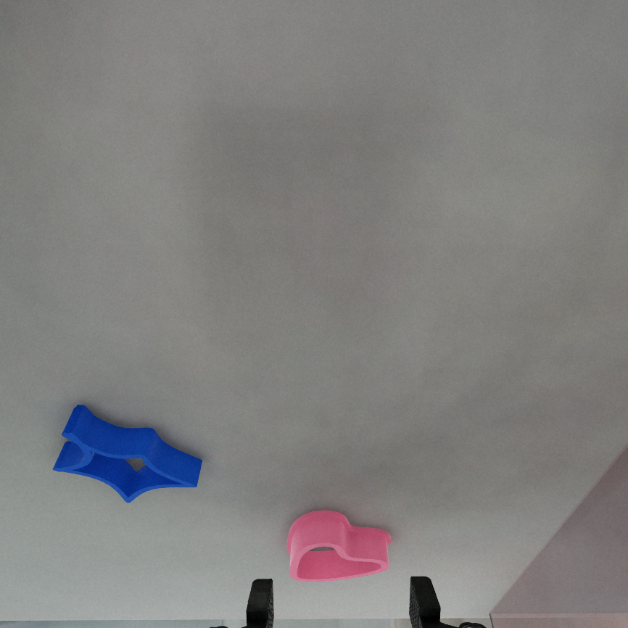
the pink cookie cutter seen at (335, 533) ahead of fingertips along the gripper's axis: 20 millimeters
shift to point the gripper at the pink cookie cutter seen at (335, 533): Left by 2 millimeters and up by 18 millimeters
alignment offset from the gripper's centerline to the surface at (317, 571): Left by 10 millimeters and down by 18 millimeters
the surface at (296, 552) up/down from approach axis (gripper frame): Up by 7 millimeters
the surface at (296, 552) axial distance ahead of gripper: 23 millimeters
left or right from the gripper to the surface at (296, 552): Left
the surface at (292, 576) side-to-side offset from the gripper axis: Left by 22 millimeters
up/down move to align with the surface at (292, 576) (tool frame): Down by 17 millimeters
